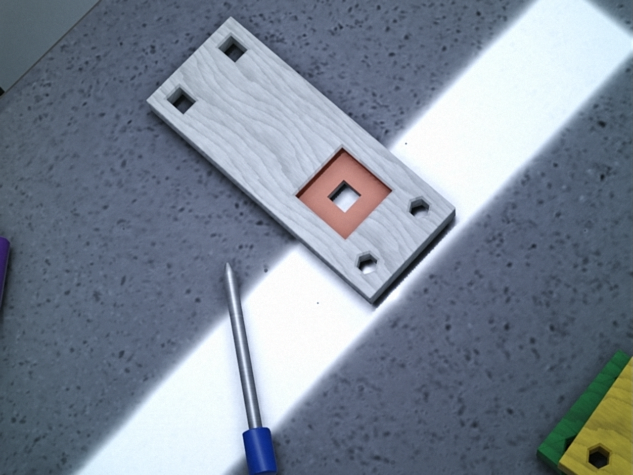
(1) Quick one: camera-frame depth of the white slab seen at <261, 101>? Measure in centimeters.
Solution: 77.2 cm
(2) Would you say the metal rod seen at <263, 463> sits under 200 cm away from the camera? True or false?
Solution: True
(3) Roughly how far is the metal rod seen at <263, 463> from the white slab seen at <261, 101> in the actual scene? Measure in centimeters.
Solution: 16.6 cm
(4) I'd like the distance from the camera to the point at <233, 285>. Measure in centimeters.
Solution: 75.2 cm
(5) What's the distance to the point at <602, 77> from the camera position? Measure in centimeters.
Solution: 77.3 cm
